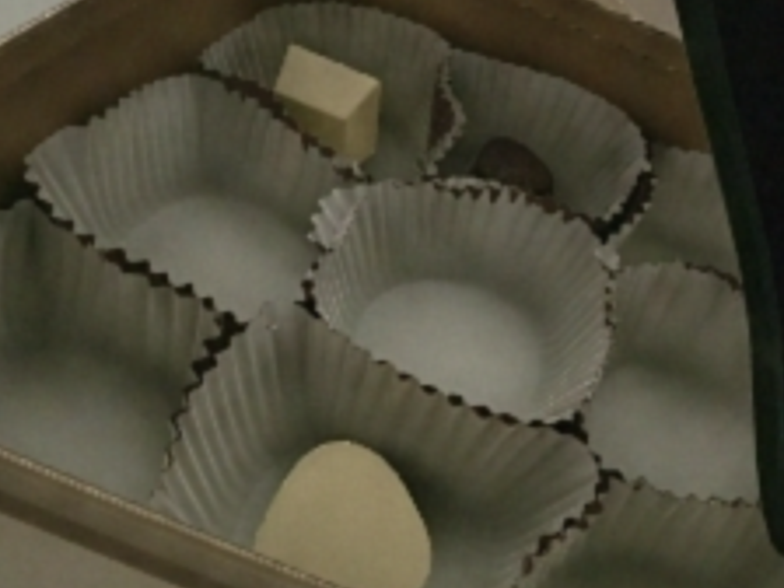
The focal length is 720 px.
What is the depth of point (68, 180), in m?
0.158
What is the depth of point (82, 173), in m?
0.162
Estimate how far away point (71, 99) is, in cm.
15.2
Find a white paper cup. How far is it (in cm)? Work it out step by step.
Position in the image: (589, 155)
Edges: (431, 116), (644, 171)
Size in the image = √((644 - 431)² + (171 - 116)²) = 220 px
Real size ≈ 6.4 cm
Distance from the camera = focal length · real size / size in the image = 720 · 6.4 / 220 = 20.9 cm
